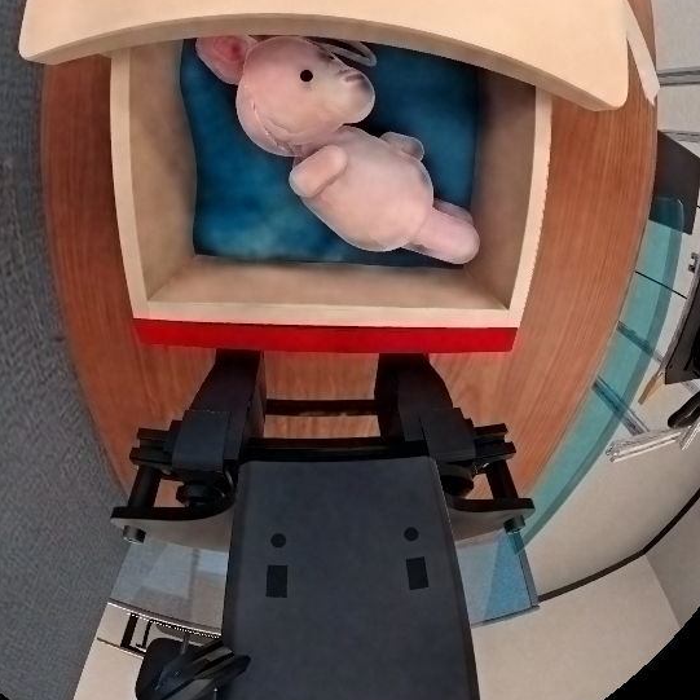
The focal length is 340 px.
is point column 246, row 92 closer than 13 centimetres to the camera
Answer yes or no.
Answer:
Yes.
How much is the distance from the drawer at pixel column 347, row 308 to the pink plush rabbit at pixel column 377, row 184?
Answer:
3.4 centimetres or so.
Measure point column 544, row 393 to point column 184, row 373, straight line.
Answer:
Approximately 25.0 centimetres.
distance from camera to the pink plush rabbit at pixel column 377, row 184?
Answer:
About 8.2 centimetres from the camera.
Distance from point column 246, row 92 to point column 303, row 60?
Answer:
Approximately 1.7 centimetres.
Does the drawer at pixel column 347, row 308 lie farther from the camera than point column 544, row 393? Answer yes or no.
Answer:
No.
